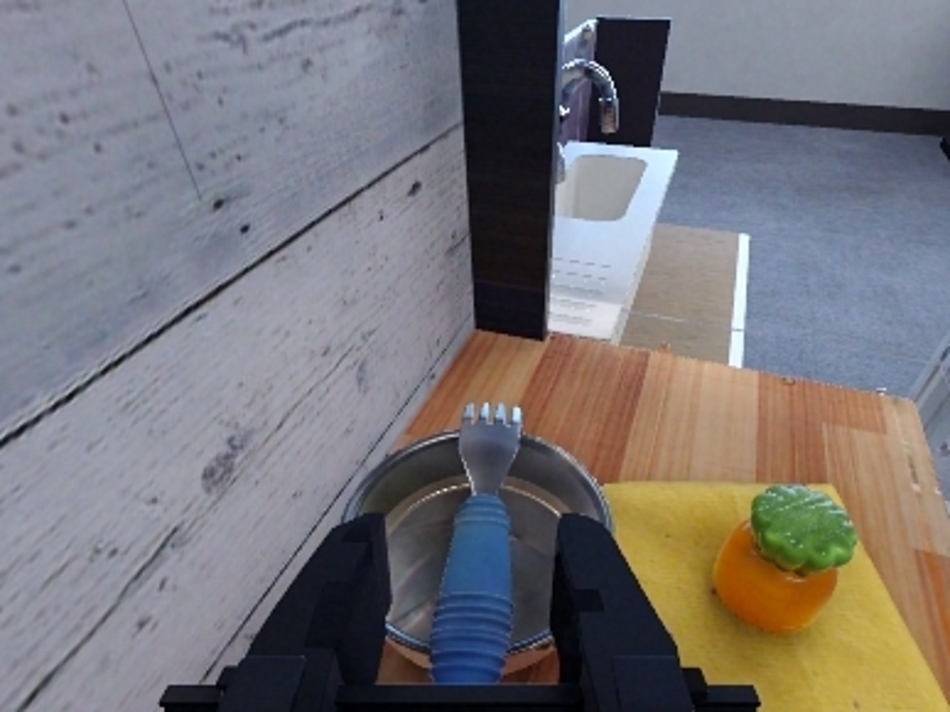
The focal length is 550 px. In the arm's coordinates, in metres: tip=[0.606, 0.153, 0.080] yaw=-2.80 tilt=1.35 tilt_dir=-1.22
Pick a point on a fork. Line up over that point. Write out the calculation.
Fork: at (467, 627)
Spot straight below the gripper: (477, 639)
Offset right in the picture ≈ -0.003 m
Offset up in the picture ≈ 0.004 m
Picture right, in the arm's axes = (cos(yaw), sin(yaw)) = (cos(-2.80), sin(-2.80)) = (-0.942, -0.335)
Picture up, in the arm's axes = (-sin(yaw), cos(yaw)) = (0.335, -0.942)
Move = offset right × picture right + offset up × picture up = -0.003 × (-0.942, -0.335) + 0.004 × (0.335, -0.942) = (0.004, -0.003) m
Goal = tip + move = (0.606, 0.153) + (0.004, -0.003) = (0.610, 0.150) m
Length of the move = √(0.004² + (-0.003)²) = 0.005 m
Lined up already (within 0.02 m)? 0.005 < 0.02, so yes
